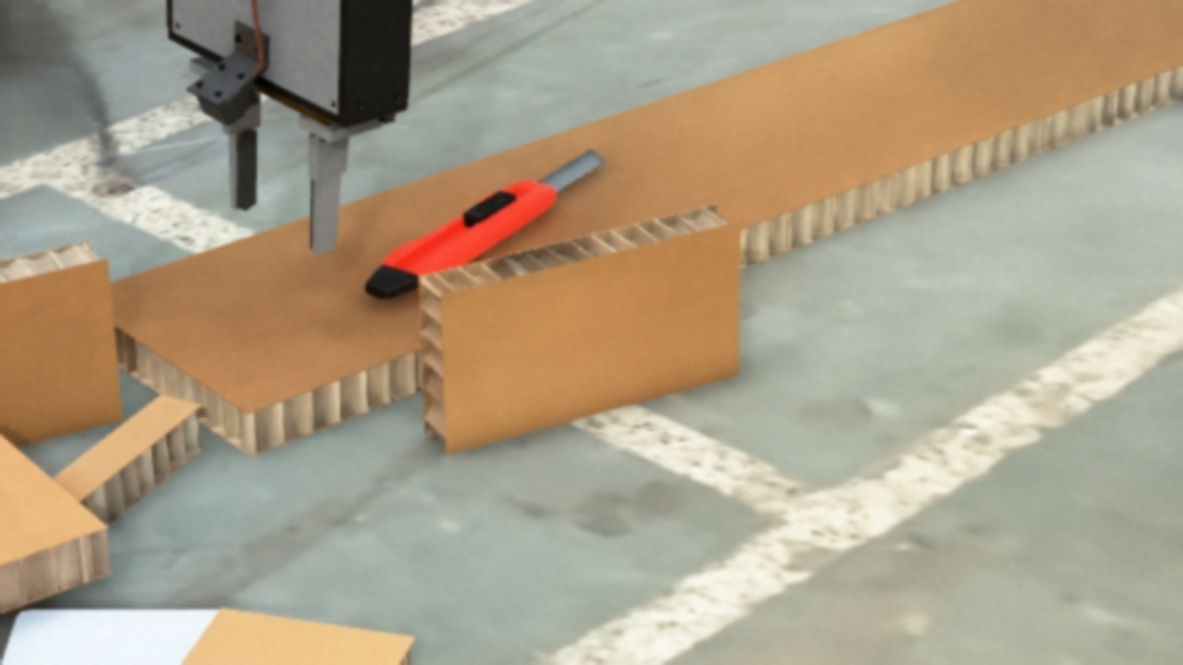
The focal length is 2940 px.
Prompt: Tell me the width of the brown cardboard block near x=488, y=324 in the real world. In meters, please.
Response: 0.10m

Prompt: Along its longest axis, how long is the brown cardboard block near x=488, y=324 in meters?
Response: 0.18m

Prompt: Which one is closer to the lens, the red utility knife near x=527, y=204 or the narrow brown cardboard offcut, in this image?
Response: the narrow brown cardboard offcut

Prompt: Find the depth of the brown cardboard block near x=488, y=324. In meters, please.
Response: 1.53m

Prompt: Measure the narrow brown cardboard offcut near x=115, y=464 to the red utility knife near x=527, y=204, straight line. In meters, please.
Response: 0.34m

